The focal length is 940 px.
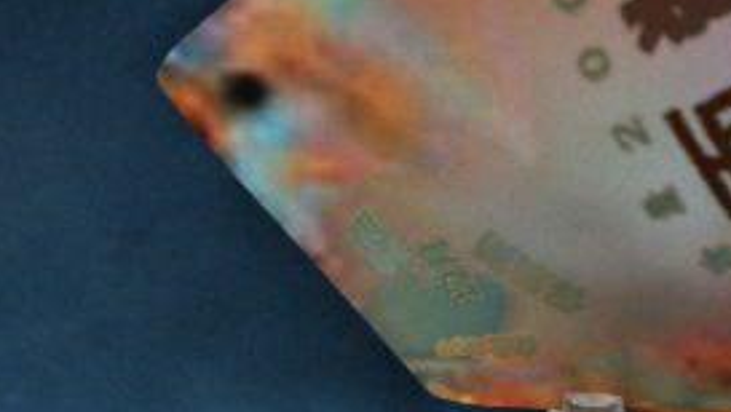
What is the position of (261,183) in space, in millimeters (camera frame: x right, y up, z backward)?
(-15, 3, -149)

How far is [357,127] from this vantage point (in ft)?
0.458

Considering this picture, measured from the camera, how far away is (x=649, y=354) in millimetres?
139

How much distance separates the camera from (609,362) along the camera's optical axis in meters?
0.143

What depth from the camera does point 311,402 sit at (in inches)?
6.81

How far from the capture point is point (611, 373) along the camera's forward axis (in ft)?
0.473

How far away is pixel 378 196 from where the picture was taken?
14.4 cm

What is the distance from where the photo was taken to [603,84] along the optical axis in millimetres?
119

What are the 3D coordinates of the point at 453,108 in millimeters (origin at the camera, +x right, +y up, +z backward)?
(13, 13, -131)

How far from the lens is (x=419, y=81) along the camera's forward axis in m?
0.132

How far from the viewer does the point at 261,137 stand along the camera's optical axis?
0.147 m

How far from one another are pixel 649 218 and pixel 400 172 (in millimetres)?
38

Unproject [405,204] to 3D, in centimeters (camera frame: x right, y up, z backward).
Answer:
(0.6, 0.0, -14.3)
